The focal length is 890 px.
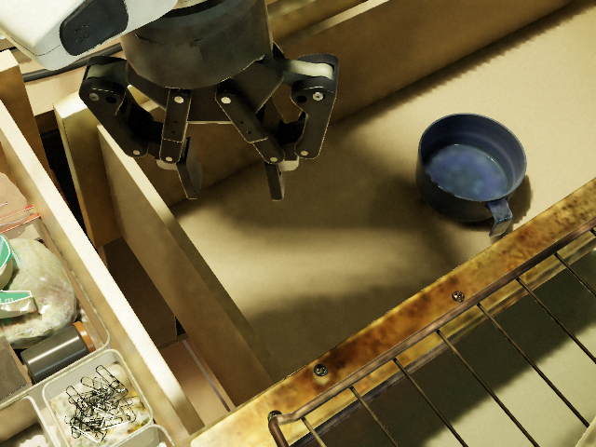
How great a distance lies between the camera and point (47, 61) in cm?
36.0

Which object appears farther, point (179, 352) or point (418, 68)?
point (179, 352)

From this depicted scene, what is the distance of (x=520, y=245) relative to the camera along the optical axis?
0.54 m

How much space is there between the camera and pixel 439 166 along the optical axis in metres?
0.92

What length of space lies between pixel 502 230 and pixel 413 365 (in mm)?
411

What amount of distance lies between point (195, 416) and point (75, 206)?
3.344ft

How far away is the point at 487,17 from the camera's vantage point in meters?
0.97

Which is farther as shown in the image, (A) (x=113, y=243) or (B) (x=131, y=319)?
(A) (x=113, y=243)

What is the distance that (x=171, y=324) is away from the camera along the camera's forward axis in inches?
55.07

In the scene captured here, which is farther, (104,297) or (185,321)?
(185,321)

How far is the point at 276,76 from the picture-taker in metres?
0.46

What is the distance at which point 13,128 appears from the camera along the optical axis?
72.3 cm

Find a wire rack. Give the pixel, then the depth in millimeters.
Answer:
(372, 366), 408 millimeters

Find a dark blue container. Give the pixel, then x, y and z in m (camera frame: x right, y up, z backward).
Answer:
[458,169], at (0.167, 0.057, -0.924)

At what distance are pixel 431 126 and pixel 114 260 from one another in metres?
0.47

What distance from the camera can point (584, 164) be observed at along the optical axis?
943 millimetres

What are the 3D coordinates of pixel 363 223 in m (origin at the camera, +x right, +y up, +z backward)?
(0.065, 0.000, -0.886)

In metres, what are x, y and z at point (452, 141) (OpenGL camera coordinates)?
(0.162, 0.087, -0.934)

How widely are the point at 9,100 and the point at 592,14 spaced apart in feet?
2.25
